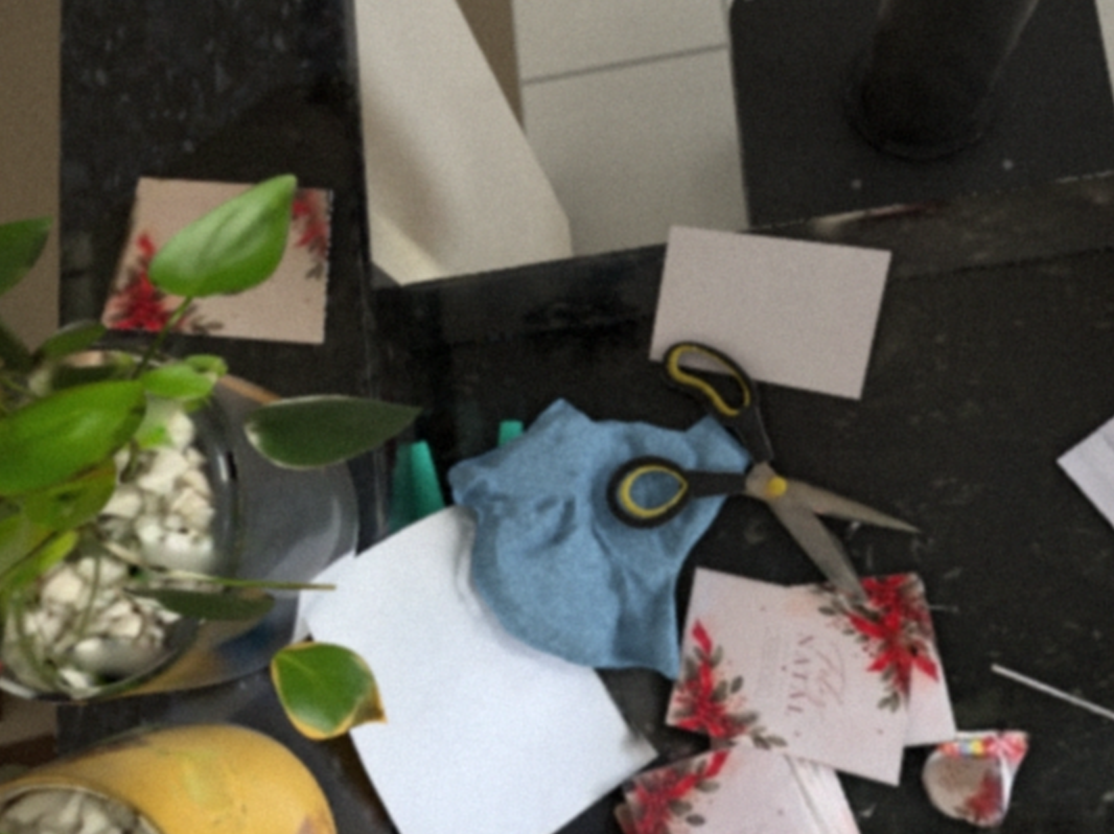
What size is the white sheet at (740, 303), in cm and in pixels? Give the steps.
Actual span ≈ 14.9 cm
Edge pixels: (660, 290), (875, 325)
Span in the image = √((875 − 660)² + (325 − 290)²) = 218 px
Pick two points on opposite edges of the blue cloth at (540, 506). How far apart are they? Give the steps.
Actual span ≈ 16.5 cm
Edge pixels: (449, 476), (685, 554)
Span in the image = √((685 − 449)² + (554 − 476)²) = 249 px
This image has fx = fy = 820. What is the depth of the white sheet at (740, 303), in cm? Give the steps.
Depth = focal length × actual span ÷ span in the image = 820 × 14.9 ÷ 218 = 56.0 cm
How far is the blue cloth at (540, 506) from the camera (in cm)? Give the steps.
Depth = focal length × actual span ÷ span in the image = 820 × 16.5 ÷ 249 = 54.3 cm
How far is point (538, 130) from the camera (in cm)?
159.0
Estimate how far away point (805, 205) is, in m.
1.101
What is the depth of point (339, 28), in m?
0.558
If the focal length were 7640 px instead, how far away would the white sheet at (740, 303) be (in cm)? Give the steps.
Depth = focal length × actual span ÷ span in the image = 7640 × 14.9 ÷ 218 = 522.2 cm
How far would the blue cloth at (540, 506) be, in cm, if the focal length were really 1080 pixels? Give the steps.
Depth = focal length × actual span ÷ span in the image = 1080 × 16.5 ÷ 249 = 71.6 cm
